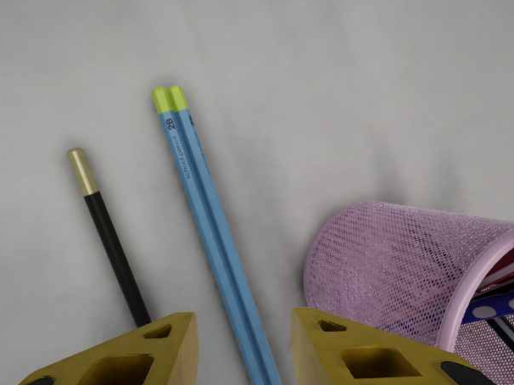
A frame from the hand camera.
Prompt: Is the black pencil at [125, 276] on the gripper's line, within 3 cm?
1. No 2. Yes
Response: 1

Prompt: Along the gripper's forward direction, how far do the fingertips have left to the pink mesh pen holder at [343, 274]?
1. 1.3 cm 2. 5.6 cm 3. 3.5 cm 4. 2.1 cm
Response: 2

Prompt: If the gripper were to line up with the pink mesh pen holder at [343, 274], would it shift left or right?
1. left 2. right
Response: 2

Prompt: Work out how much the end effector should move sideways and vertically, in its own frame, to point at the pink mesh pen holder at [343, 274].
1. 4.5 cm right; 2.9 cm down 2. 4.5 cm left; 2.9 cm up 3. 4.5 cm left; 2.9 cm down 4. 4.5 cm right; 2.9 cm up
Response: 1

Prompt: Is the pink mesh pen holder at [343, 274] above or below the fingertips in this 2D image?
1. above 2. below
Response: 1

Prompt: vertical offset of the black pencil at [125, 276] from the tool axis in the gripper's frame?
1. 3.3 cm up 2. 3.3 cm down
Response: 2

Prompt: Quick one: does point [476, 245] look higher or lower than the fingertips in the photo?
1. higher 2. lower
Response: 1

